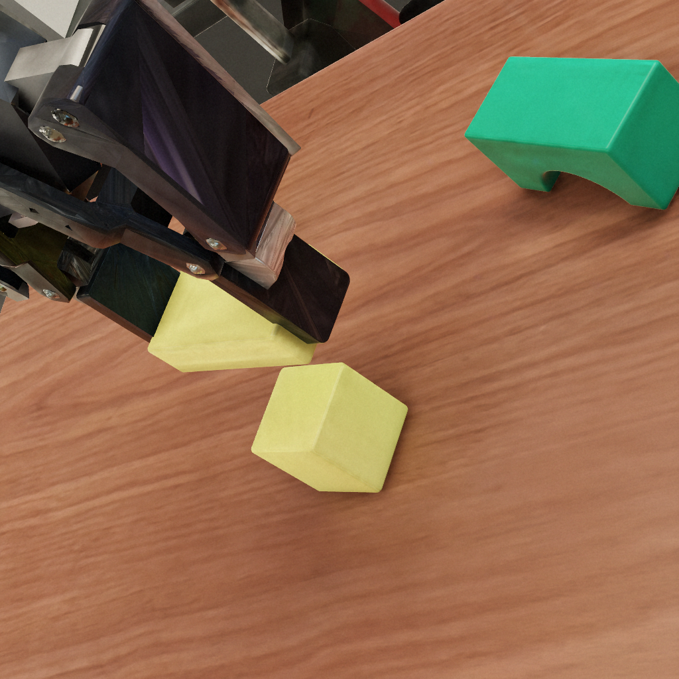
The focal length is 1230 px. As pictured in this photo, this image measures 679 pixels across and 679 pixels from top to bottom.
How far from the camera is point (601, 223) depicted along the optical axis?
13.96 inches

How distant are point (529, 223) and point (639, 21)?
0.07 meters

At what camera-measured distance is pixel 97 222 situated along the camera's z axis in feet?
0.92

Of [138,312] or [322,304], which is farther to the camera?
[138,312]

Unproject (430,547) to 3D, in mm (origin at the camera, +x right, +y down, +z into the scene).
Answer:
(25, 57, 340)

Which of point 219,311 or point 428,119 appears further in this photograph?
point 428,119

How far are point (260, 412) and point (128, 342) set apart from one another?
0.12 metres

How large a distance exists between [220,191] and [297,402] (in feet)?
0.37

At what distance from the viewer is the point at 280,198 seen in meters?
0.49

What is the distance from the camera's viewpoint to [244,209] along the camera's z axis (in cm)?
26.8

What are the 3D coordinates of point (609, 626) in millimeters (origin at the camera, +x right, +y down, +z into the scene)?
(63, 67, 287)

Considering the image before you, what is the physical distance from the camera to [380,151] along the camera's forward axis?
1.498 ft

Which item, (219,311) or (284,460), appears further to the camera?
(284,460)

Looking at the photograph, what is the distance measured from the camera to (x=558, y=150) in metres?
0.34

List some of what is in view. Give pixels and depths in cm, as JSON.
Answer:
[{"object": "yellow cube", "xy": [343, 453], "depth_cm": 35.4}, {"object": "green arch block", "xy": [591, 130], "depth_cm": 32.9}]

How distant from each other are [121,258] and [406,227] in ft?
0.36

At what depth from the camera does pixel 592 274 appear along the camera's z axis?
347 millimetres

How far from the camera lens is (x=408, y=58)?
47.5 cm
